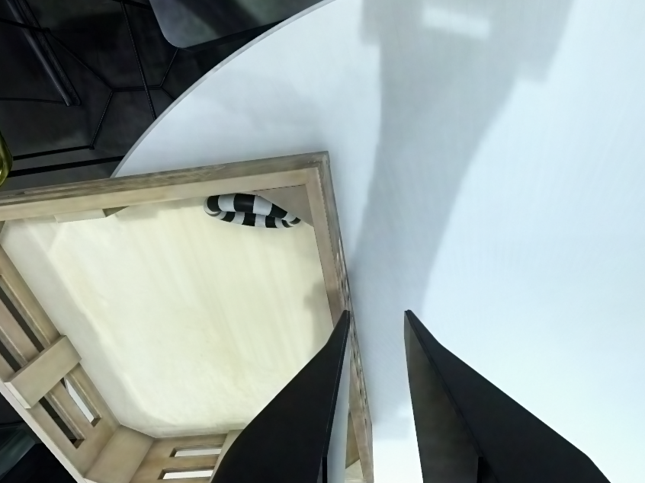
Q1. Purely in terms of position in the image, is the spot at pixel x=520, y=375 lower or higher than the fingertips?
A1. Lower

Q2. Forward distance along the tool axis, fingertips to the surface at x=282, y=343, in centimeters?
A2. ~13.8 cm

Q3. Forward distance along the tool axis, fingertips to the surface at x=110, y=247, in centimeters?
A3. ~11.4 cm

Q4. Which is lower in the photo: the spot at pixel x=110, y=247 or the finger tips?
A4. The finger tips

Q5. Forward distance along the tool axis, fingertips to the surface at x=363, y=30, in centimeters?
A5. ~7.4 cm

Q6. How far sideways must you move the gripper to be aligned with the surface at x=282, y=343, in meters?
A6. Left: 0.077 m

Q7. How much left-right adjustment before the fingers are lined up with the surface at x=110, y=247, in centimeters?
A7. Left: 20.5 cm

